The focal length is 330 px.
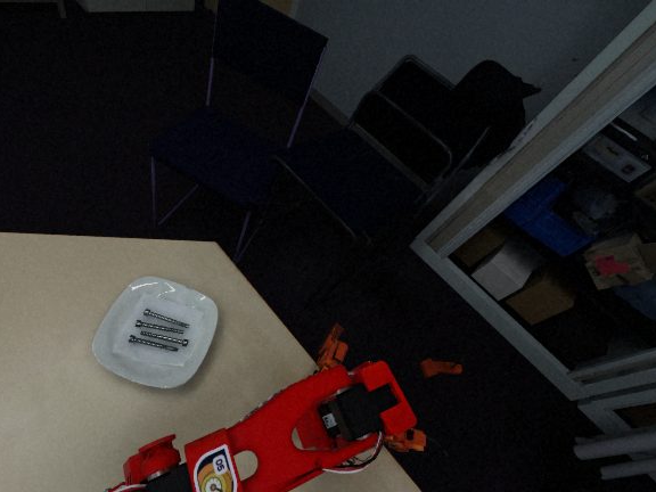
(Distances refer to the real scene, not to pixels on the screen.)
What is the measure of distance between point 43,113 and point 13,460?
1.789 meters

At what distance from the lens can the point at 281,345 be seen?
1.712ft

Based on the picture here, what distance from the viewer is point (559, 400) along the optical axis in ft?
5.544

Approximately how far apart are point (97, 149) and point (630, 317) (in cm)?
240.6

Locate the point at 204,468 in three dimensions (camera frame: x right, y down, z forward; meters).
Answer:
(-0.079, 0.139, 0.199)

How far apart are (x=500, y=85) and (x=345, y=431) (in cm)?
130.9

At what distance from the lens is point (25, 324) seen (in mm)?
391

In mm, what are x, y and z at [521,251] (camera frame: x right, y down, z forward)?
(975, 25, 1867)

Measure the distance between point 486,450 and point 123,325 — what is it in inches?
58.16

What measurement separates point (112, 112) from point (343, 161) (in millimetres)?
1324

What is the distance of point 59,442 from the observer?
0.345 meters

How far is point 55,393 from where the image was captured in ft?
1.202

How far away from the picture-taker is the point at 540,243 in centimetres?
156.5

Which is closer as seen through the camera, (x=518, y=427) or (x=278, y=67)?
(x=278, y=67)

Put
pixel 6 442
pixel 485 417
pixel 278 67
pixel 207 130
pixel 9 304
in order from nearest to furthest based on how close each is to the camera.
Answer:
pixel 6 442 → pixel 9 304 → pixel 278 67 → pixel 207 130 → pixel 485 417

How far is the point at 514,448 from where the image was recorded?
144.4 centimetres

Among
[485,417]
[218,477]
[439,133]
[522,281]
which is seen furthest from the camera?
[522,281]

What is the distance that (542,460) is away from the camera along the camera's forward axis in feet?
4.803

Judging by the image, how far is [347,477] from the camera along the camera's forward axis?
0.455 metres

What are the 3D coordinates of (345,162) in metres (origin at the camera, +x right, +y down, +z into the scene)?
(0.054, -0.316, 1.265)

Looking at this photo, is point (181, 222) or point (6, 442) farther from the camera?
point (181, 222)

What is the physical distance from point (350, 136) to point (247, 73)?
0.476 meters

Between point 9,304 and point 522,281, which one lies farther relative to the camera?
point 522,281
